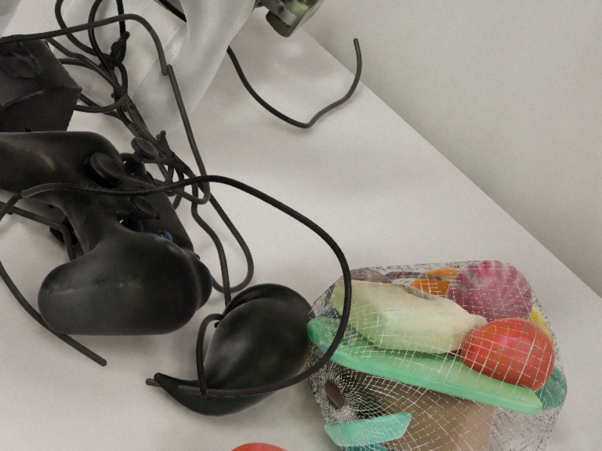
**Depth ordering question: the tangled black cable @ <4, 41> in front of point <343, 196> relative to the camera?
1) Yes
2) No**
1

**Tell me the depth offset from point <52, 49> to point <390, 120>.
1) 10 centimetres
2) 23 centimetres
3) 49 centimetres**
2

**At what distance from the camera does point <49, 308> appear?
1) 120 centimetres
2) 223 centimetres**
1

